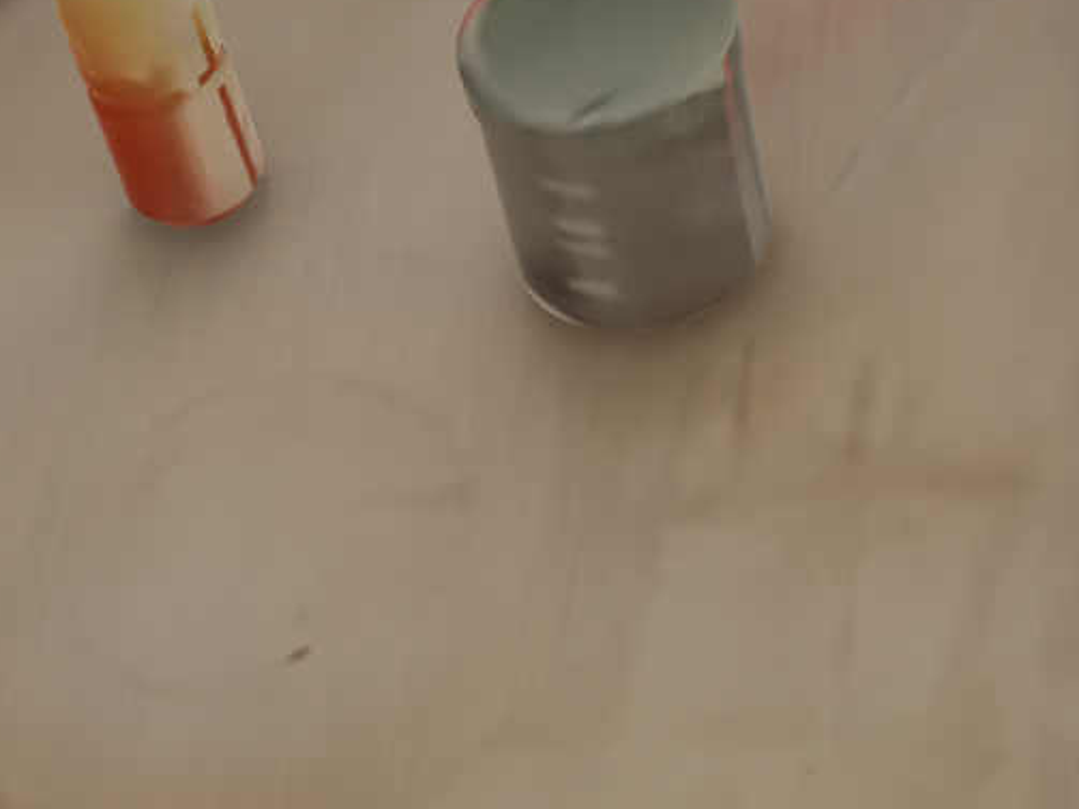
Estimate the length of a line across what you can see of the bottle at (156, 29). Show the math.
Physical size ≈ 5.5 cm
Edge pixels: (75, 57), (214, 10)
Apparent size = √((214 − 75)² + (57 − 10)²) = 147 px
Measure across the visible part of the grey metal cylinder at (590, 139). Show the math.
Physical size ≈ 9.6 cm
Edge pixels: (490, 165), (750, 100)
Apparent size = √((750 − 490)² + (165 − 100)²) = 268 px
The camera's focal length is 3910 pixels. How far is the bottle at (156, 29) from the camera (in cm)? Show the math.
Depth = focal length × physical size / apparent size = 3910 × 5.5 / 147 = 146.3 cm
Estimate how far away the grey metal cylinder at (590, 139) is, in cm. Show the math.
Depth = focal length × physical size / apparent size = 3910 × 9.6 / 268 = 140.1 cm
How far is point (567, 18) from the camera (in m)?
1.40
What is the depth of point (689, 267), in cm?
141.2
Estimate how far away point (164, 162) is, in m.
1.48
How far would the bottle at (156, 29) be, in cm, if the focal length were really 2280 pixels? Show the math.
Depth = focal length × physical size / apparent size = 2280 × 5.5 / 147 = 85.3 cm
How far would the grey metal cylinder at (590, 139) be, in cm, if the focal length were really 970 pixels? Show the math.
Depth = focal length × physical size / apparent size = 970 × 9.6 / 268 = 34.7 cm
